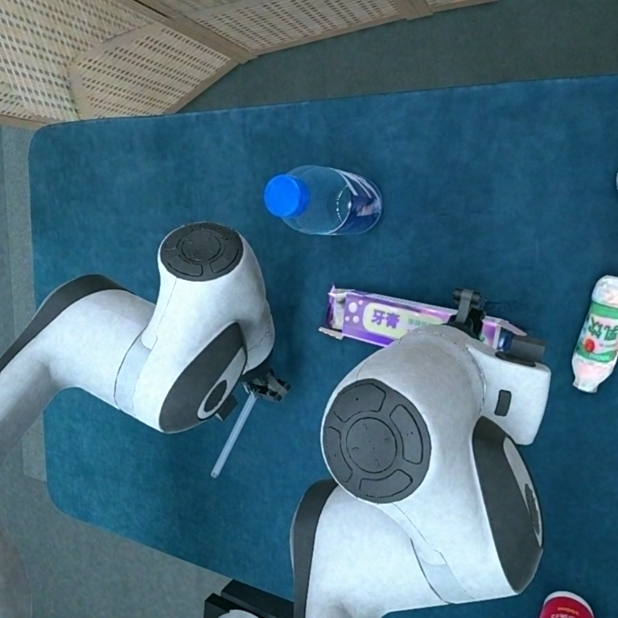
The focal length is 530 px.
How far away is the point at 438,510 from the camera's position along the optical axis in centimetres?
30.9

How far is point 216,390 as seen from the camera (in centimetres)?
45.3

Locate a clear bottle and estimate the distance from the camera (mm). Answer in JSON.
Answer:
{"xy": [348, 197], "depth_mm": 541}

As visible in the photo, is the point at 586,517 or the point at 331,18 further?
the point at 331,18

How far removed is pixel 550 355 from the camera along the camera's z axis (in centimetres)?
58.9

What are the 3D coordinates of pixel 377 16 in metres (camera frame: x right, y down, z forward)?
(0.166, -0.705, 1.280)

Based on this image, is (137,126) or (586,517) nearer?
(586,517)

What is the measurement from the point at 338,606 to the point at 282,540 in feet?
1.493

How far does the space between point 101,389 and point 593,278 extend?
497 mm

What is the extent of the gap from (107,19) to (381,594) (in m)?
1.232

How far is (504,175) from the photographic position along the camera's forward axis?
0.586m

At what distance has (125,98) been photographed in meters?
1.451

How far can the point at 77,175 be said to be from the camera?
87.1 centimetres

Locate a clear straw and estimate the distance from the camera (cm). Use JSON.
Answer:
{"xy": [249, 400], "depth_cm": 75.1}

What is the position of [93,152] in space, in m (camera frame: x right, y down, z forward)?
(-0.344, -0.250, 0.848)

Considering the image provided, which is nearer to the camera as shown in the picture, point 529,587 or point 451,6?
point 529,587

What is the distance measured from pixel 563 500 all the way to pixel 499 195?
351 millimetres

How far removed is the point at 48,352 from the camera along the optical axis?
44.3 centimetres

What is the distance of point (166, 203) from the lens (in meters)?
0.798
